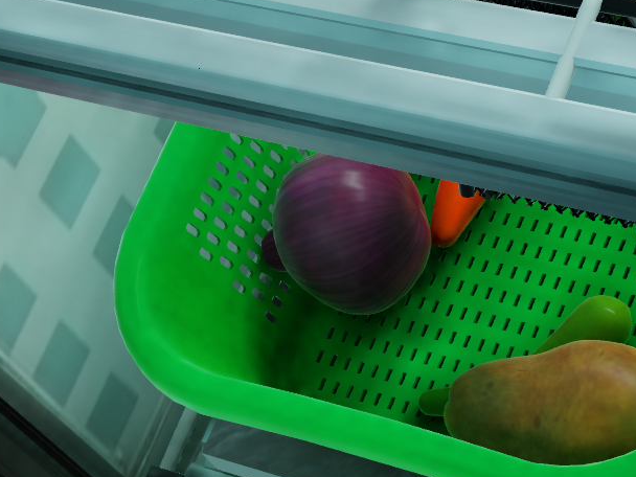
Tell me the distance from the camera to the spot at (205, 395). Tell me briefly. I'd estimate 92.3 centimetres.
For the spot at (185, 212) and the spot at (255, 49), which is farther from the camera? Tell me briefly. I'd go with the spot at (185, 212).
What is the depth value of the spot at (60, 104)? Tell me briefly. The spot at (60, 104) sits about 99.7 centimetres away.
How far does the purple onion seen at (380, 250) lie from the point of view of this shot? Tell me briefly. It's 98.0 centimetres away.
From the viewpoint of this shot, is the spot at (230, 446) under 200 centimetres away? yep
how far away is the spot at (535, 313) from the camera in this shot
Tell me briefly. Maybe 99.9 centimetres.
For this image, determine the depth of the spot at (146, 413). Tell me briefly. Roughly 109.8 centimetres from the viewpoint.
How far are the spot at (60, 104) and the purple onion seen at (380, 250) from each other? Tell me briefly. Around 14.0 centimetres.
